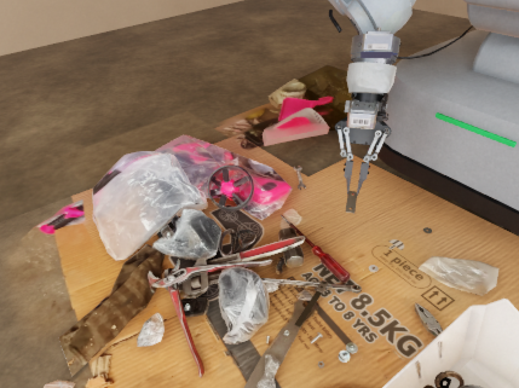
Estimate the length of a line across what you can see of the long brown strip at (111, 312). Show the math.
Real size ≈ 26.2 cm
Opposite edges: (67, 362), (163, 254)
Size in the image = √((163 − 67)² + (362 − 254)²) = 144 px
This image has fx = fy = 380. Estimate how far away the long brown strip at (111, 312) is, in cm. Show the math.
Distance from the camera = focal length × real size ÷ size in the image = 380 × 26.2 ÷ 144 = 69.1 cm
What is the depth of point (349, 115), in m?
0.563
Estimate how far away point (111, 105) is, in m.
1.431
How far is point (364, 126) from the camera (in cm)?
56.4
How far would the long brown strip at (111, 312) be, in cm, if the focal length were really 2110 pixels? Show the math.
Distance from the camera = focal length × real size ÷ size in the image = 2110 × 26.2 ÷ 144 = 383.9 cm
